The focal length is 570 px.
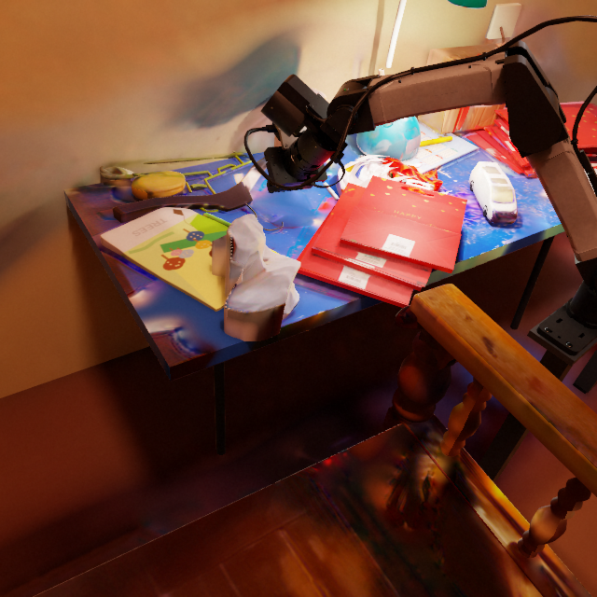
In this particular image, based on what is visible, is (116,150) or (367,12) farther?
(367,12)

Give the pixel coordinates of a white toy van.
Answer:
(490, 174)

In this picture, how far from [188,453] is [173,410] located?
0.402 ft

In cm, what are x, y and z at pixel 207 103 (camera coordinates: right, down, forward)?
(-17.9, -38.5, 111.7)

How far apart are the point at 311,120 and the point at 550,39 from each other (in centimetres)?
110.4

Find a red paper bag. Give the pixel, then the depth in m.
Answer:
[396, 220], 1.020 m

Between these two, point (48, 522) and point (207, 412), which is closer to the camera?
point (48, 522)

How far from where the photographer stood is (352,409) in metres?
1.386

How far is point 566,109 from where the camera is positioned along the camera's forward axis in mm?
1431

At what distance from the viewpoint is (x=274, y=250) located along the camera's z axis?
1.013m

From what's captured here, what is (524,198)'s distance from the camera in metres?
1.252

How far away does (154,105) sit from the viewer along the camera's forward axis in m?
1.059

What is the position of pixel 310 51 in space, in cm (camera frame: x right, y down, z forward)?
(2.4, -51.1, 117.3)

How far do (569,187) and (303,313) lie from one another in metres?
0.423

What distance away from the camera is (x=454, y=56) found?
1.315 metres

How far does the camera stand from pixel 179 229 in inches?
39.41

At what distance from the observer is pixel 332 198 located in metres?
1.168

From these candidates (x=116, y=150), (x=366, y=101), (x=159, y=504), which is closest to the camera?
(x=366, y=101)

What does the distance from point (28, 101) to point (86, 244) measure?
0.317m
